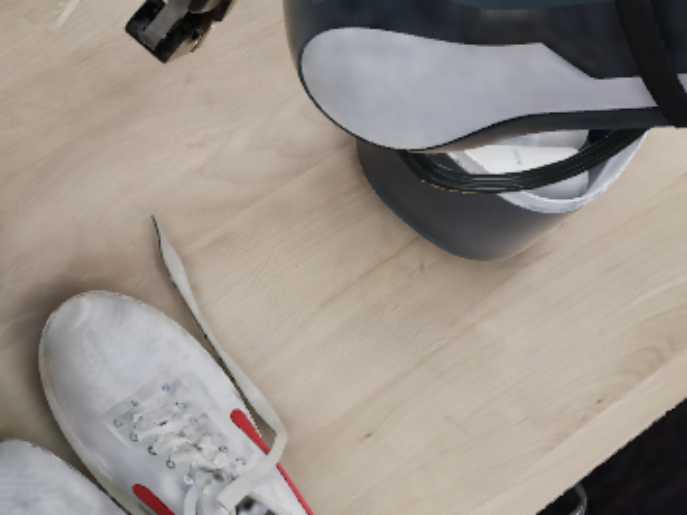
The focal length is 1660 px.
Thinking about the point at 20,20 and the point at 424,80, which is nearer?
the point at 424,80

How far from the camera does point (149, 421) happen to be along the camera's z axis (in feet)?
2.73

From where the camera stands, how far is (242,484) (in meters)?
0.81

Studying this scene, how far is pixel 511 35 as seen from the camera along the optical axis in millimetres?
573

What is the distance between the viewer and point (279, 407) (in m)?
0.91

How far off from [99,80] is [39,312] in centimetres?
14.2

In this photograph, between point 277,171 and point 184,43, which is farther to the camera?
point 277,171

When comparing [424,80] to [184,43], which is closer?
[424,80]

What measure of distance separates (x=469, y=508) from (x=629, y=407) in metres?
0.12

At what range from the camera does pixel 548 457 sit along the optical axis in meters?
0.95

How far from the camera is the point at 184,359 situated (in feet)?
2.85

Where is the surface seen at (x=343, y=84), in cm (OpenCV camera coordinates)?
(0.0, -6.4, 61.7)

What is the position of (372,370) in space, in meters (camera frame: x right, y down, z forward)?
(0.016, 0.063, 0.932)

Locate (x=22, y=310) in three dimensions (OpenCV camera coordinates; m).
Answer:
(-0.171, 0.028, 0.880)

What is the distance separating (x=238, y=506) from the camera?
0.84 metres

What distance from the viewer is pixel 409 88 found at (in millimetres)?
604

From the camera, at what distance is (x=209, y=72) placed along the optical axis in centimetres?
95.7

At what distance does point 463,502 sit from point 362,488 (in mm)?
59

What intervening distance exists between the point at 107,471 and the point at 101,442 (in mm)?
18

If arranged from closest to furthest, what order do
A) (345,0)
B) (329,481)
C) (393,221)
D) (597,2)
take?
(597,2), (345,0), (329,481), (393,221)

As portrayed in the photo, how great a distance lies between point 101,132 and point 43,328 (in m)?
0.12

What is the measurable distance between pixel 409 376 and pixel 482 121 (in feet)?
1.14

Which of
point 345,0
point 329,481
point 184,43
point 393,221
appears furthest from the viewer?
point 393,221
